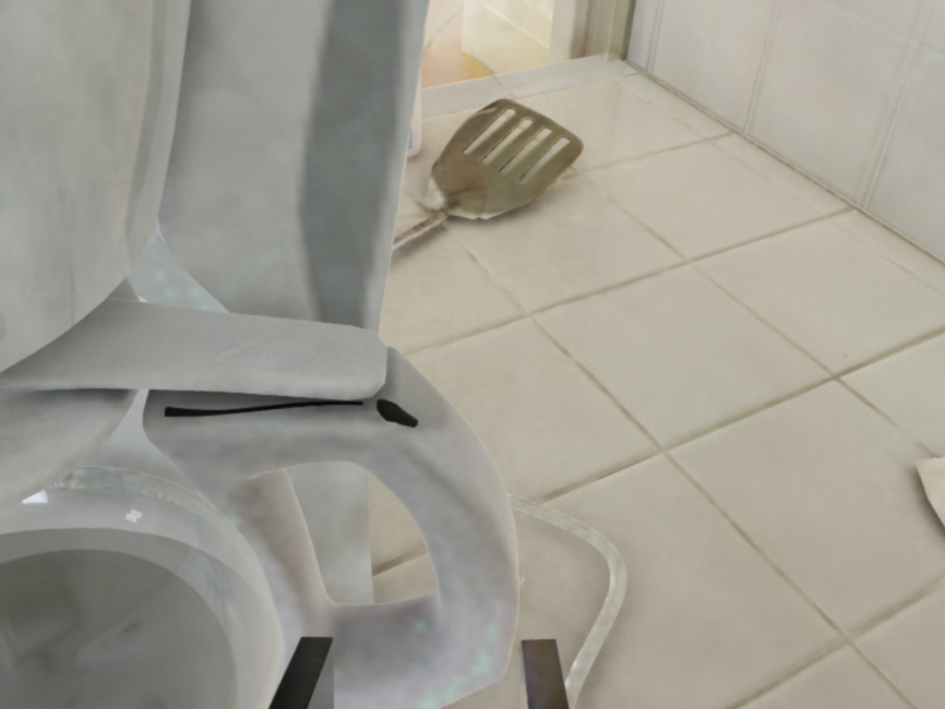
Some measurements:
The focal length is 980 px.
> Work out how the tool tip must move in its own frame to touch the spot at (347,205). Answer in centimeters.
left 2.0cm, up 10.0cm, forward 3.2cm
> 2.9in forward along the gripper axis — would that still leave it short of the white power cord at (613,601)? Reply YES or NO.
YES
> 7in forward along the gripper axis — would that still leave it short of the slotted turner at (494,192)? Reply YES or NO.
YES
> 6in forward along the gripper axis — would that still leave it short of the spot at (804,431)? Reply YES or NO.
YES
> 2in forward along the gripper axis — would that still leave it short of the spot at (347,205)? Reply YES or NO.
NO
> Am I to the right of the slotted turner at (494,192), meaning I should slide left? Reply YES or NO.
NO
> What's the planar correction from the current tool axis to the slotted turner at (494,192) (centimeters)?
right 2.0cm, up 11.7cm
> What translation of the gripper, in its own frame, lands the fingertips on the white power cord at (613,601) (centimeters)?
right 5.8cm, down 3.5cm, forward 13.8cm
